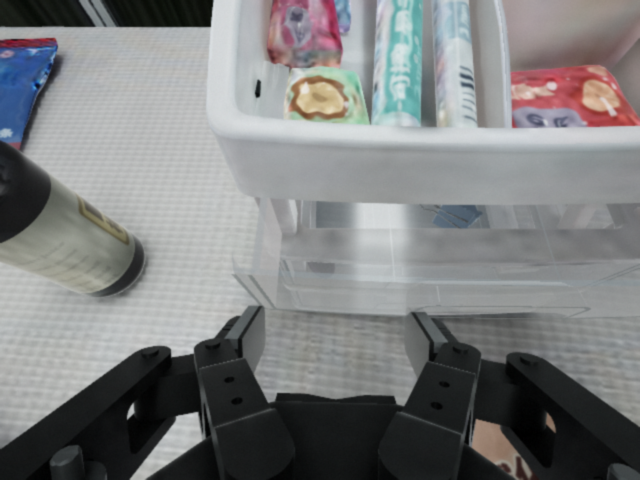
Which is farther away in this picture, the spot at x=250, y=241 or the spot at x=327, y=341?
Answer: The spot at x=250, y=241
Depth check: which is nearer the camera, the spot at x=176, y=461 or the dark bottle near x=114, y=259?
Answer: The spot at x=176, y=461
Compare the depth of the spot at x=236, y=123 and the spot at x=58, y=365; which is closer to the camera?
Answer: The spot at x=236, y=123
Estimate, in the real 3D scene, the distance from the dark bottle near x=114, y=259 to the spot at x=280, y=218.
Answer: 190 mm
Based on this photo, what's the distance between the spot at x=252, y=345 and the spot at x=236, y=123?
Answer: 85 mm
